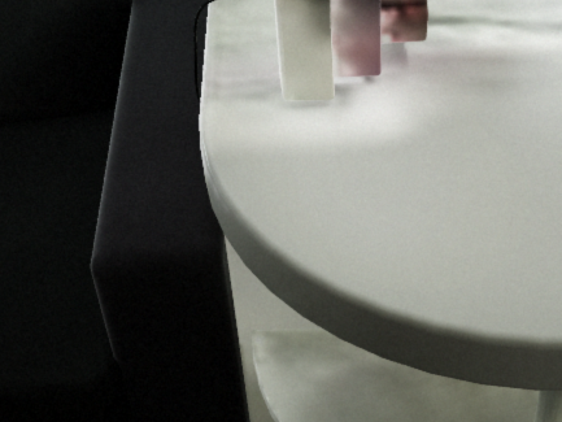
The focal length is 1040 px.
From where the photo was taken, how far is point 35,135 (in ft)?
5.965

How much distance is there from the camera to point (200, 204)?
4.510 feet

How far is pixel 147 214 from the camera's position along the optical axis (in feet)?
4.483

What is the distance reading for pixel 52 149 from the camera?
5.856 ft

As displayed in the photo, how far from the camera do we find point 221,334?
55.19 inches

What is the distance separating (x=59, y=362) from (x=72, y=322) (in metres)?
0.073

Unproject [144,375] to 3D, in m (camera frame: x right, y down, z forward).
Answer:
(-0.189, 0.228, 1.445)

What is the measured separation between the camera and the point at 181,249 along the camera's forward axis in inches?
51.94

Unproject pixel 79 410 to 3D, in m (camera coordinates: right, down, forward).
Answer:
(-0.274, 0.272, 1.421)

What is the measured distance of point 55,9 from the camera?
1740 mm

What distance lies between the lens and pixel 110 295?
133.8cm

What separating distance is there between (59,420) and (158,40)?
61.1cm

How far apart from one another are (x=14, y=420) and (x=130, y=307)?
247 mm

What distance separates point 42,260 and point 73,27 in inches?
16.63

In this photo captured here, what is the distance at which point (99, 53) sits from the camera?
180.0 centimetres

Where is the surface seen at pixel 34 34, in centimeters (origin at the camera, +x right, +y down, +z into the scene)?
(-41.5, -29.7, 175.8)
